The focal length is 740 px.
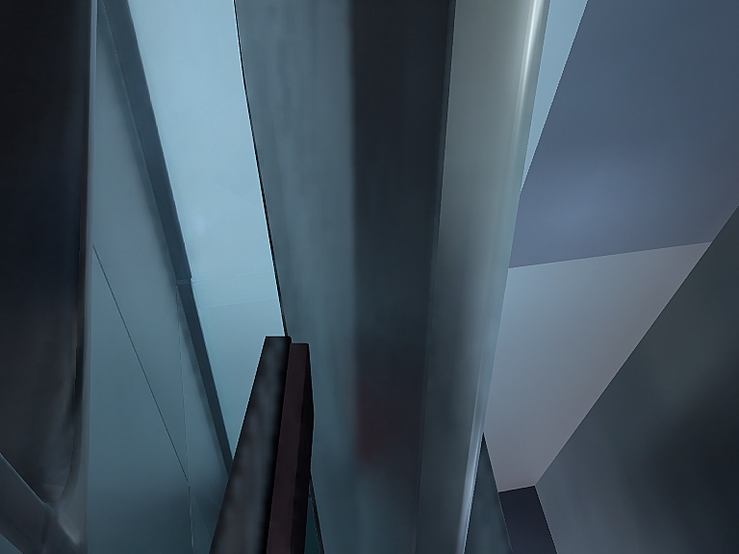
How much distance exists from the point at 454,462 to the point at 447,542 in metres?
0.011

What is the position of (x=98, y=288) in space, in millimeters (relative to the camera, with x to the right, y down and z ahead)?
(-366, 15, 1000)

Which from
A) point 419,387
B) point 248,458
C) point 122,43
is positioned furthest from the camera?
point 122,43

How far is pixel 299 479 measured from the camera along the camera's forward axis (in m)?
0.106

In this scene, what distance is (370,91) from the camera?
0.062 m

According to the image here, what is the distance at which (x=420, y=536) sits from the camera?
0.061m

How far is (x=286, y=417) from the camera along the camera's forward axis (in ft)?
0.359

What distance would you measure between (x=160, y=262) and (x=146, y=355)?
461 mm

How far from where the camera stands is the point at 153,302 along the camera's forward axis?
1.557 m

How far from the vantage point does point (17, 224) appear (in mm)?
371

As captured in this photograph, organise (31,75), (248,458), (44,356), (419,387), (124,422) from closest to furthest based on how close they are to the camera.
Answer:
(419,387) < (248,458) < (44,356) < (31,75) < (124,422)

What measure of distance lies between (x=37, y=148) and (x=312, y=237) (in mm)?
318

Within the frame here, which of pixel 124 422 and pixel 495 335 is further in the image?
pixel 124 422

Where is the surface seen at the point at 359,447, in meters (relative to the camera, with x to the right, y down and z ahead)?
(-0.001, 0.023, 0.098)

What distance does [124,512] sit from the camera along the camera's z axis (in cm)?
98.2

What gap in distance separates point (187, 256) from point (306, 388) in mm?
1980

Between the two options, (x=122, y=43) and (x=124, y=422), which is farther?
(x=122, y=43)

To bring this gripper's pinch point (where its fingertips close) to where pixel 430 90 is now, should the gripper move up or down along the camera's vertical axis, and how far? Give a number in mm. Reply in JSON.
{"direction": "up", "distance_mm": 31}

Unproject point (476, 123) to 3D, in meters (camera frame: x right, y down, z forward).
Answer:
(0.005, -0.008, 0.037)

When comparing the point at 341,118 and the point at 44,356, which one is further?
the point at 44,356

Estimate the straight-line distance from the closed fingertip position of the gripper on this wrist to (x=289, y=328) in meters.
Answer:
0.181

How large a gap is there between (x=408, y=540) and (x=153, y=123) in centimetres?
165.1

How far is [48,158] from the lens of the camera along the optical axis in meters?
0.401

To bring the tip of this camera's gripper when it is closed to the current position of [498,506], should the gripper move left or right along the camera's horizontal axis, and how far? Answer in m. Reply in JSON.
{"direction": "right", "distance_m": 0.018}

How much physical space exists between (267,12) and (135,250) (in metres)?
1.229

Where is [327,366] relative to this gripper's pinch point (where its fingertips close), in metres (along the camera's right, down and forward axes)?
(-0.007, -0.002, 0.014)

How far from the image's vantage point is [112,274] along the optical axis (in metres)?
1.116
